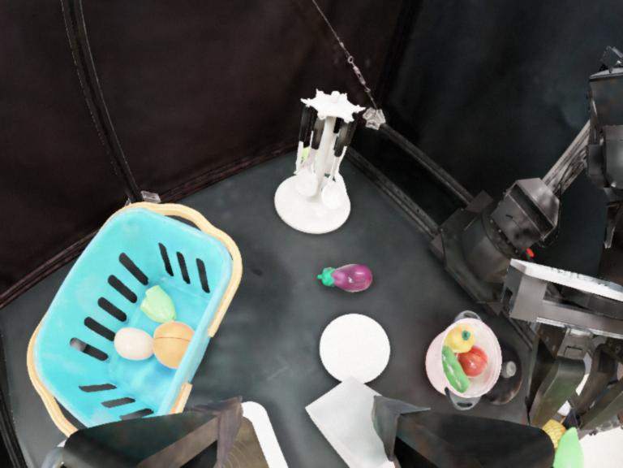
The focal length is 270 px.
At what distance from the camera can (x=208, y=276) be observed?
32.2 centimetres

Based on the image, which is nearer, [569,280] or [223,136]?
[569,280]

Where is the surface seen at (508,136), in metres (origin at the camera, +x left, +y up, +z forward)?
(-0.418, 0.206, 0.447)

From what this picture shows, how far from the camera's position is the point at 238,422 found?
92 mm

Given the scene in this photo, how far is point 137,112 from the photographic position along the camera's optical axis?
30.2cm

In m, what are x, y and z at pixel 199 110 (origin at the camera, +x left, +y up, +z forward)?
(0.178, 0.194, 0.374)

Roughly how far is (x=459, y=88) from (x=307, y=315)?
535mm

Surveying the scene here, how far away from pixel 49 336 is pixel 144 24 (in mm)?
378

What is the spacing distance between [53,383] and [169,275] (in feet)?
0.749

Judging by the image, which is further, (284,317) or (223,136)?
(223,136)

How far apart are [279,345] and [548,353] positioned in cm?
30.9

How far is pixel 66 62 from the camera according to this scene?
0.585ft

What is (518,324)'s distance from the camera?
15.04 inches

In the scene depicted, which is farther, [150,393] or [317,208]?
[317,208]

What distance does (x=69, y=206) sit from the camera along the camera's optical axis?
1.015 ft

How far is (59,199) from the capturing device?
288 millimetres

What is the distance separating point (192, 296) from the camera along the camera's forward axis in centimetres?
35.8
